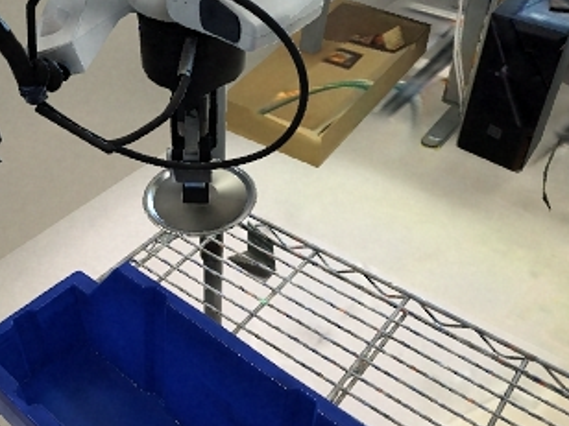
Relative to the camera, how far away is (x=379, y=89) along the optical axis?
2369 millimetres

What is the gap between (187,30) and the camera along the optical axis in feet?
1.33

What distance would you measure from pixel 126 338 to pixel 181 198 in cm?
12.7

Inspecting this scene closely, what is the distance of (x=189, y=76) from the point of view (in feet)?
1.24

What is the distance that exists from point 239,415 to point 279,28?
0.928ft

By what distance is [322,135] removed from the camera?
2.01 m

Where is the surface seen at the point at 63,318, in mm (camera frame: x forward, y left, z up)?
(570, 197, -95)

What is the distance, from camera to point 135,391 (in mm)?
563

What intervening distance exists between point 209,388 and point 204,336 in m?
0.05

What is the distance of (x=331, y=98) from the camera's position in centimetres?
218.7

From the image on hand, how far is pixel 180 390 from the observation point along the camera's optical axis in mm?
522

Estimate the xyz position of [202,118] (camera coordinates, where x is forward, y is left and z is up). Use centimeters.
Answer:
(45.1, 5.8, 6.6)

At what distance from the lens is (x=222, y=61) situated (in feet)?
1.42

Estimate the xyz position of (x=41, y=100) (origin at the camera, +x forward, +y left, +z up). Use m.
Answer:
(0.363, 0.140, 0.065)

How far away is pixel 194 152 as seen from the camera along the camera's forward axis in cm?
44.7
